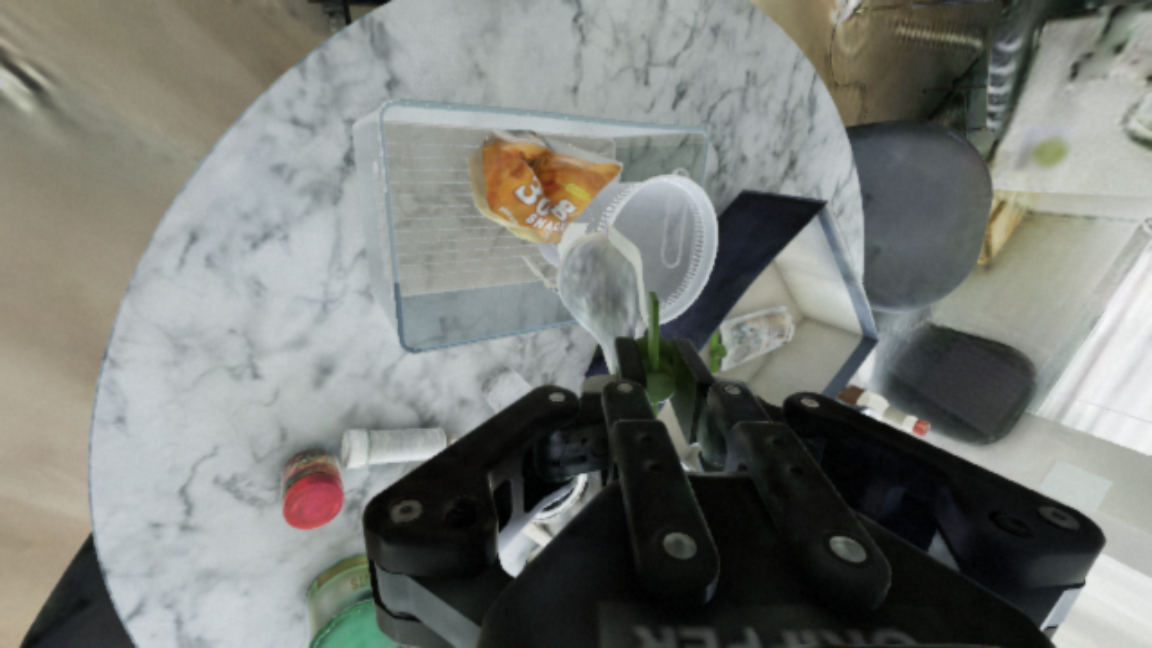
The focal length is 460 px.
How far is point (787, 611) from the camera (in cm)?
6.6
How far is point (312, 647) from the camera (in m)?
0.392
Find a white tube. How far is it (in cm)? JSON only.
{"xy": [400, 449], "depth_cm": 42.1}
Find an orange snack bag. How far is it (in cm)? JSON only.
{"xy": [512, 168], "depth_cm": 35.0}
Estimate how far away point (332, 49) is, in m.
0.328
